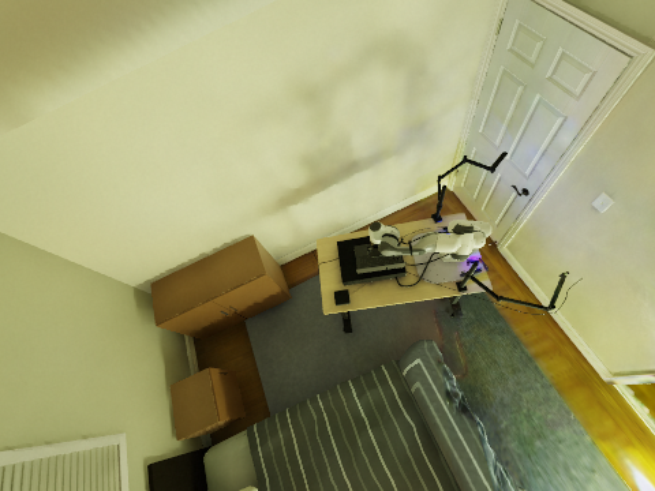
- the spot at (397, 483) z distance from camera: 219 centimetres
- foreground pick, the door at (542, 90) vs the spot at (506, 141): the door at (542, 90)
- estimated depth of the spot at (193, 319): 280 centimetres
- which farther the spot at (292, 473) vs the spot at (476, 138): the spot at (476, 138)
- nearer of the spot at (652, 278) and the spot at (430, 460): the spot at (652, 278)
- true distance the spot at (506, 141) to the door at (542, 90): 50 centimetres
